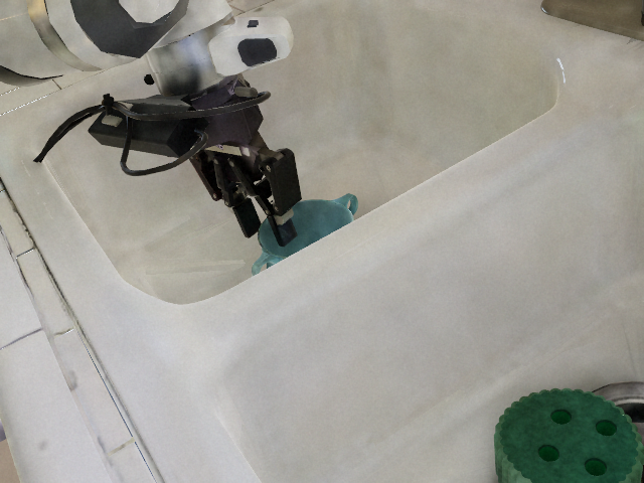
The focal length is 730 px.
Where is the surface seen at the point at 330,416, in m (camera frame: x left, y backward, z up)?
(-0.006, -0.536, -0.128)

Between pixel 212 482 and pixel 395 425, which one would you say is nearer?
pixel 212 482

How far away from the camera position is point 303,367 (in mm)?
503

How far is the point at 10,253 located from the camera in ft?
1.784

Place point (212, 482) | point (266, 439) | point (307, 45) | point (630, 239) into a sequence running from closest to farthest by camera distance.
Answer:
point (212, 482), point (266, 439), point (630, 239), point (307, 45)

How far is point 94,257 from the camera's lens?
52.3 centimetres

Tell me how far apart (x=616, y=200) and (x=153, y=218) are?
505mm

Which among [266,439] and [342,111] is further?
[342,111]

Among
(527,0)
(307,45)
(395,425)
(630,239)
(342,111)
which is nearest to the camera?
(395,425)

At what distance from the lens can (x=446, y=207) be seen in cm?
52.3

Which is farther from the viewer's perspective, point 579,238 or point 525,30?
point 525,30

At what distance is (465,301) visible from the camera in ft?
1.848

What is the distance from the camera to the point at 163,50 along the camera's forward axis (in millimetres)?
618

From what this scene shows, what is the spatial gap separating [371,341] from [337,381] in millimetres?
38

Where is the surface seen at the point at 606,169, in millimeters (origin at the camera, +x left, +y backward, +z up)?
(-227, -585, 57)

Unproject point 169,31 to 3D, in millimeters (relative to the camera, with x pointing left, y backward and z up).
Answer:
(121, -580, 166)

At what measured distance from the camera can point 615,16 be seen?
62.1 cm

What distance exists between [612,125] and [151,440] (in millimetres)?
414

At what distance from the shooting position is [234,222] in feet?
2.846

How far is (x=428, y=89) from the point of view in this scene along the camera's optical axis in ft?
2.708

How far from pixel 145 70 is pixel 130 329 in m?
0.418

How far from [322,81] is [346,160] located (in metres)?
0.103

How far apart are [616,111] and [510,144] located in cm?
8.6
